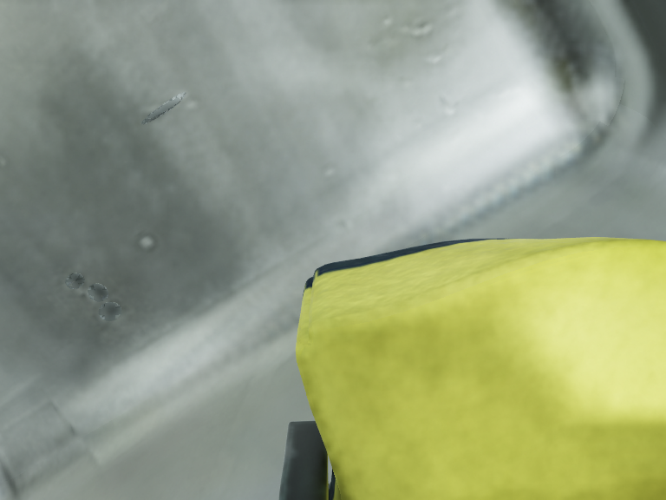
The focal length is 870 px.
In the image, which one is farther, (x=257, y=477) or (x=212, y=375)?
(x=212, y=375)

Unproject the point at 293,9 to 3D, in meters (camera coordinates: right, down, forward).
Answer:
(-0.016, -0.096, 0.351)

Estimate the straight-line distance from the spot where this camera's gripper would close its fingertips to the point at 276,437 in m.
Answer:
0.185

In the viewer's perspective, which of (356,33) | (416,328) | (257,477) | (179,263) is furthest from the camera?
(179,263)

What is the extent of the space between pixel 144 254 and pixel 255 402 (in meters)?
0.086

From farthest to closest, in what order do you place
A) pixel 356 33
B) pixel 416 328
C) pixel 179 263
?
pixel 179 263
pixel 356 33
pixel 416 328

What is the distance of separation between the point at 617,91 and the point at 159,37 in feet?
0.610

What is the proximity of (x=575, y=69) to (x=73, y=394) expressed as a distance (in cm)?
27.7

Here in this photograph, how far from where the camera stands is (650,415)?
13.7cm

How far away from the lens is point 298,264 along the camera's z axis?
39.5 centimetres

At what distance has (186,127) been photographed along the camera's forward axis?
14.68 inches

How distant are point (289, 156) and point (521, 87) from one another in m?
0.102

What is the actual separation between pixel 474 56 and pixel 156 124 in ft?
0.448

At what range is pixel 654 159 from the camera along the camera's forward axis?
320 mm

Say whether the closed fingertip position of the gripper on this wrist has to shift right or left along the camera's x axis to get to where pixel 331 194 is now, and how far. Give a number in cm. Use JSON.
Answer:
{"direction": "left", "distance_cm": 3.1}

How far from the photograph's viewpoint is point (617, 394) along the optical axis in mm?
137

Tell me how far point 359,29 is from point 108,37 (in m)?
0.102

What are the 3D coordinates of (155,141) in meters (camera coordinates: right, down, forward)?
(-0.076, -0.047, 0.376)

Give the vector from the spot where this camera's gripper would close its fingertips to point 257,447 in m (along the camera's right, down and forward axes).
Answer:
(-0.060, 0.038, 0.176)

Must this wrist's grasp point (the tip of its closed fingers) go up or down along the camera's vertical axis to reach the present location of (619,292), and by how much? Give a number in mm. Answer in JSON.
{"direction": "up", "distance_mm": 33}

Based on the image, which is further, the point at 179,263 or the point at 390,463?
the point at 179,263

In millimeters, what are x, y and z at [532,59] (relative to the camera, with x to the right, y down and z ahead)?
(82, -78, 356)

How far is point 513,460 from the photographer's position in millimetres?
137

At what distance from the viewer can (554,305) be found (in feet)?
0.433

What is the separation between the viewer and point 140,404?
0.416 m

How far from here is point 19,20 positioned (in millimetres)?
357
